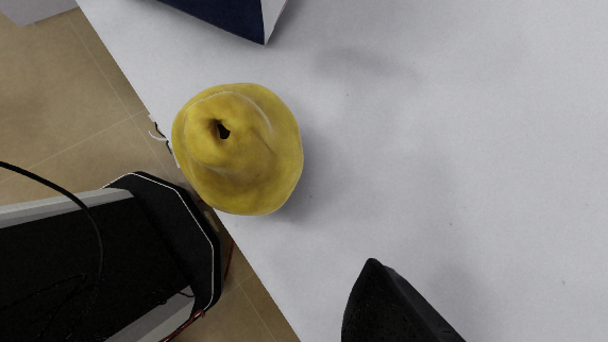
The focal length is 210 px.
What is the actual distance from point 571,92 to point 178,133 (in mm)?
344

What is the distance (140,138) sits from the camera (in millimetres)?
836

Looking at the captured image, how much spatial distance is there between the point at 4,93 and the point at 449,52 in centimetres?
148.7

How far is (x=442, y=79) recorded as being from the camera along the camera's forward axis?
0.195 meters

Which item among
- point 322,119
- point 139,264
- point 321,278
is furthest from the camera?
point 139,264

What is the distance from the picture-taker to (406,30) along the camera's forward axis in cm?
20.0

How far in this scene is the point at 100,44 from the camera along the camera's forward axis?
0.884 meters

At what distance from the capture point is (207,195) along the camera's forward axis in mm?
94

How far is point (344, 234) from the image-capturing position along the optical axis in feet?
0.484

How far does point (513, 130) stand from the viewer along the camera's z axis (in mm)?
197

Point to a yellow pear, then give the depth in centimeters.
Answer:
(257, 173), 7.9 centimeters

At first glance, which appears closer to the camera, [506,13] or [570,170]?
[570,170]

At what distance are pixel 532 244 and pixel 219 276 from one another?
0.762 meters

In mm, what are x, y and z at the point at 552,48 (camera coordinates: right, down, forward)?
(251, -126, 232)

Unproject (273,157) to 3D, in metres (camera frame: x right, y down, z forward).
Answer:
(-0.013, -0.006, 0.085)

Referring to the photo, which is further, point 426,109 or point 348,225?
point 426,109

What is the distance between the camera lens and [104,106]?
0.832 meters

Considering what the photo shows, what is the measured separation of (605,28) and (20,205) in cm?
99.7
